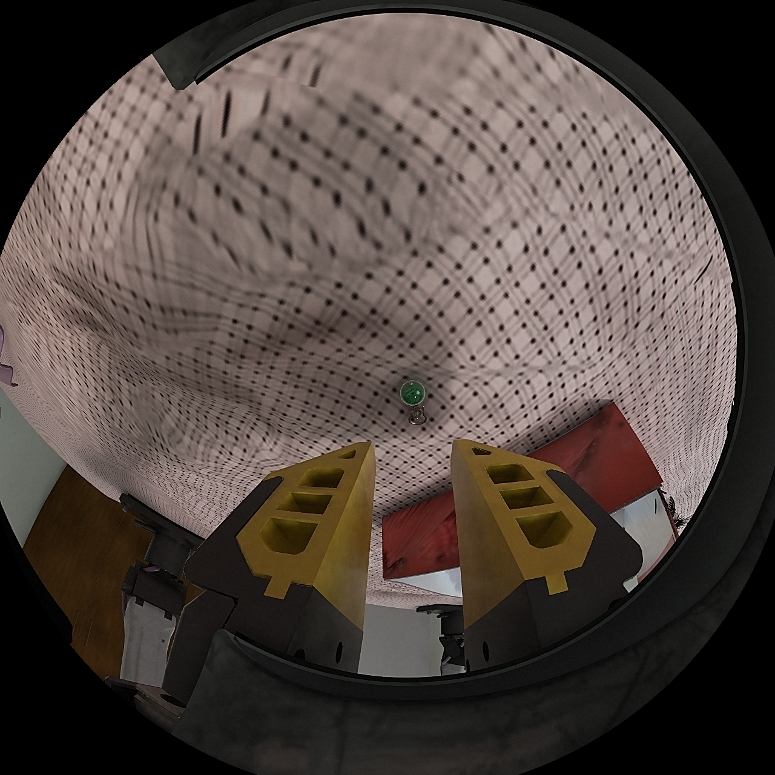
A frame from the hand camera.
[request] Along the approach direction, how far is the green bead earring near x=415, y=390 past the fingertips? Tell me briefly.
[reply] Roughly 20 mm.
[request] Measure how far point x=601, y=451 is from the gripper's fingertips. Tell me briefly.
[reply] 94 mm away.
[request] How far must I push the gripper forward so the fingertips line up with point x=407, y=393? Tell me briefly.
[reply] 20 mm.
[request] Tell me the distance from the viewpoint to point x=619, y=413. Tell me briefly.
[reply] About 107 mm from the camera.
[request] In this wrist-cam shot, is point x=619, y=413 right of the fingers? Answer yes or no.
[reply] yes
